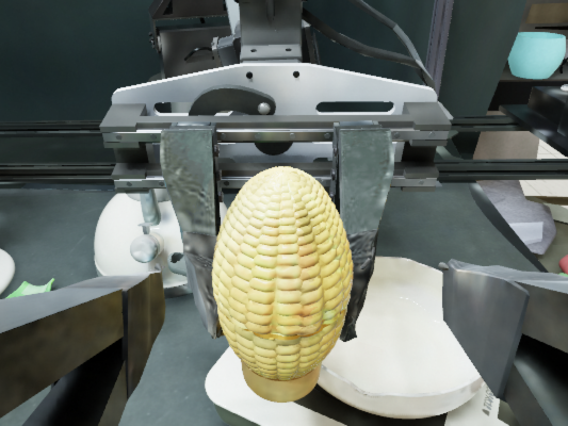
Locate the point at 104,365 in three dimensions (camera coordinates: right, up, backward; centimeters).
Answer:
(-3.4, -2.9, -9.1)

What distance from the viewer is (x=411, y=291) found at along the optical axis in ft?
1.073

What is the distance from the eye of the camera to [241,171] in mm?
222

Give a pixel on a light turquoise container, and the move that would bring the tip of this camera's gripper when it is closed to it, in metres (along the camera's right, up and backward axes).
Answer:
(540, 58), offset (0.513, 0.328, -0.867)

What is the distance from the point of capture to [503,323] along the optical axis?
93 millimetres

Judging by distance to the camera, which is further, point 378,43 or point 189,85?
point 378,43

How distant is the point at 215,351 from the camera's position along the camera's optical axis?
338mm

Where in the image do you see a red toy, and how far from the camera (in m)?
(567, 266), 0.729 m

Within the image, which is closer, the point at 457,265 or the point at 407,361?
the point at 457,265

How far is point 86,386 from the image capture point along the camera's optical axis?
8.6 cm

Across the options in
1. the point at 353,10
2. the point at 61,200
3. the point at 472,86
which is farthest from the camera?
the point at 472,86

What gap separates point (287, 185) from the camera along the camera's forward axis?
4.47 inches

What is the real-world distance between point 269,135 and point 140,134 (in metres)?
0.055

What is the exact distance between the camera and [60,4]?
662 millimetres

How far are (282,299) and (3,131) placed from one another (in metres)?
0.749

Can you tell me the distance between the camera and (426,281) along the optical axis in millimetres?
321

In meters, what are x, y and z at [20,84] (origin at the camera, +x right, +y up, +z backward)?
(-0.405, 0.197, -0.725)

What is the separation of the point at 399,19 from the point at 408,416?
0.604 meters

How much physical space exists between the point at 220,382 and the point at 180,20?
0.603 meters
